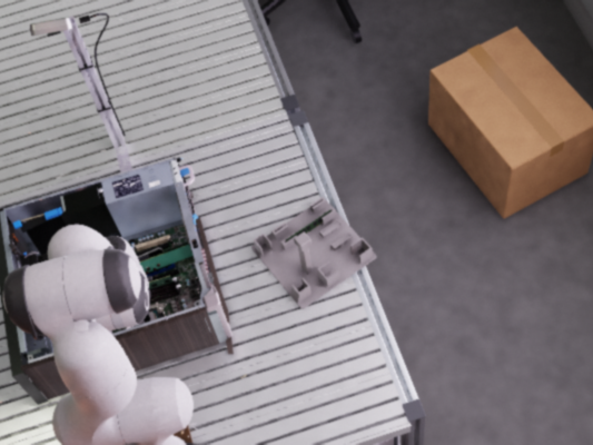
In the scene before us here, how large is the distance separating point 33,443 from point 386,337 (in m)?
0.812

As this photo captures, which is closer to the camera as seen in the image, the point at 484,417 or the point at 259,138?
the point at 259,138

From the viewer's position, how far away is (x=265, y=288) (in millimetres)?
2344

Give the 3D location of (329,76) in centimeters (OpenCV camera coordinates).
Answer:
(12.2, -53.6, 368.3)

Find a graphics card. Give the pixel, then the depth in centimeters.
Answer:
(155, 258), 231.8 centimeters

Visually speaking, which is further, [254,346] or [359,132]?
[359,132]

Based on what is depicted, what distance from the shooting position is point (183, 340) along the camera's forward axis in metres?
2.217

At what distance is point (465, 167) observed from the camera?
3401 mm

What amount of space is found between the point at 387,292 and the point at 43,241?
123.6 centimetres

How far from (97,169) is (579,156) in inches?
61.62

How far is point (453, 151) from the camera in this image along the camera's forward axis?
343.6cm

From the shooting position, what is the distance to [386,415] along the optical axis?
2.162 meters

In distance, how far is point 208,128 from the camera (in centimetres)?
259.5

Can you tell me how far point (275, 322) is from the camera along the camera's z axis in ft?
7.541

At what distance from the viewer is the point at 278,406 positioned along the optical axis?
2195 millimetres

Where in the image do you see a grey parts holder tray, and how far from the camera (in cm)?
(293,260), 237.1 cm

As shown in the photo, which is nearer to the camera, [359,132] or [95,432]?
[95,432]

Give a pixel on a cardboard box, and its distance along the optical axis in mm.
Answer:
(494, 108), 3173 mm

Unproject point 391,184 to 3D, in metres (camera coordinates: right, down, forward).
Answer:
(0.322, -0.131, 3.423)

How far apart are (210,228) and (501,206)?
121.0 centimetres
